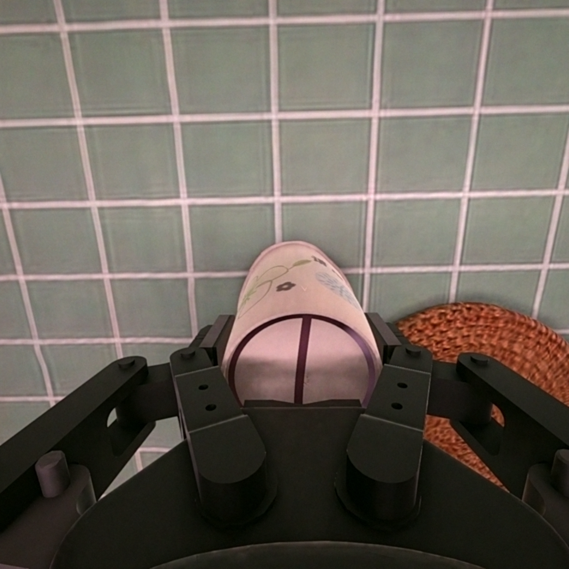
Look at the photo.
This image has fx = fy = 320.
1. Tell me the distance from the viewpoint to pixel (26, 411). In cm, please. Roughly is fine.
Approximately 20 cm
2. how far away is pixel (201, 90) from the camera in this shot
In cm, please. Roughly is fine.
Approximately 15 cm
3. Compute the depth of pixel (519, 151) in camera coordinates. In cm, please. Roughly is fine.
Approximately 16 cm
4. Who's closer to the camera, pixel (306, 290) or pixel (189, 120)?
Pixel (306, 290)
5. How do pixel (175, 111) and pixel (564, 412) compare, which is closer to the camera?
Pixel (564, 412)
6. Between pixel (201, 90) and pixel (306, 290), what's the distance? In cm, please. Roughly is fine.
Approximately 11 cm
